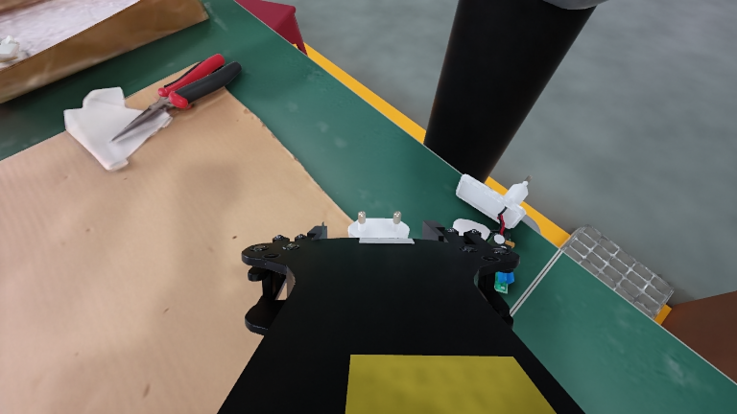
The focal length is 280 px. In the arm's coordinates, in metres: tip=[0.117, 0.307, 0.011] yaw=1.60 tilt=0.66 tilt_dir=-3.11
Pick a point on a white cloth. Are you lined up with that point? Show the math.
White cloth: pixel (99, 122)
Spot straight below the gripper: (374, 242)
Error right in the picture ≈ -0.299 m
Error up in the picture ≈ 0.167 m
Picture right, in the arm's axes = (cos(yaw), sin(yaw)) = (cos(1.60), sin(1.60)) = (-0.029, 1.000)
Picture up, in the arm's axes = (-sin(yaw), cos(yaw)) = (-1.000, -0.029)
Move = error right * picture right + error up * picture up = -0.299 * (-0.029, 1.000) + 0.167 * (-1.000, -0.029) = (-0.158, -0.304) m
Target = tip + move = (0.117, 0.307) + (-0.158, -0.304) = (-0.041, 0.003) m
Length of the move = sqrt((-0.158)^2 + (-0.304)^2) = 0.343 m
Lined up (within 0.02 m)? 0.343 >= 0.02, so no
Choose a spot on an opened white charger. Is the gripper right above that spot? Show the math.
Opened white charger: pixel (468, 193)
Spot straight below the gripper: (374, 242)
Error right in the picture ≈ 0.088 m
Error up in the picture ≈ 0.069 m
Picture right, in the arm's axes = (cos(yaw), sin(yaw)) = (cos(1.60), sin(1.60)) = (-0.029, 1.000)
Picture up, in the arm's axes = (-sin(yaw), cos(yaw)) = (-1.000, -0.029)
Move = error right * picture right + error up * picture up = 0.088 * (-0.029, 1.000) + 0.069 * (-1.000, -0.029) = (-0.072, 0.086) m
Target = tip + move = (0.117, 0.307) + (-0.072, 0.086) = (0.045, 0.393) m
Length of the move = sqrt((-0.072)^2 + 0.086^2) = 0.112 m
Lined up (within 0.02 m)? 0.112 >= 0.02, so no
